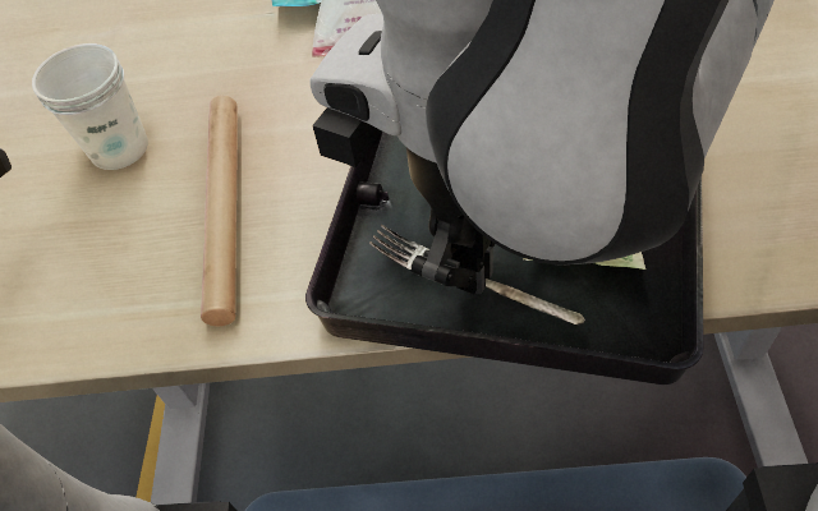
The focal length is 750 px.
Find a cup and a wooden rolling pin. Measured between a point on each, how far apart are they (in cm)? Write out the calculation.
Cup: pixel (95, 69), depth: about 68.1 cm
Wooden rolling pin: pixel (219, 281), depth: about 58.4 cm
Difference in the image plane: about 23.3 cm
Depth difference = 68.1 - 58.4 = 9.7 cm
Total distance = sqrt(difference in the image plane^2 + depth difference^2) = sqrt(23.3^2 + 9.7^2) = 25.2 cm
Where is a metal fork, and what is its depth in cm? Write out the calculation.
Pixel: (531, 303)
Edge pixels: (485, 284), (583, 321)
Size in pixels = sqrt((583 - 485)^2 + (321 - 284)^2) = 105 px
True size: about 7.6 cm
Depth = focal length * true size / size in pixels = 750 * 7.6 / 105 = 54.3 cm
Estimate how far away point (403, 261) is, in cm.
58.4
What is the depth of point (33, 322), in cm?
61.0
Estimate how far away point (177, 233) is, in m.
0.650
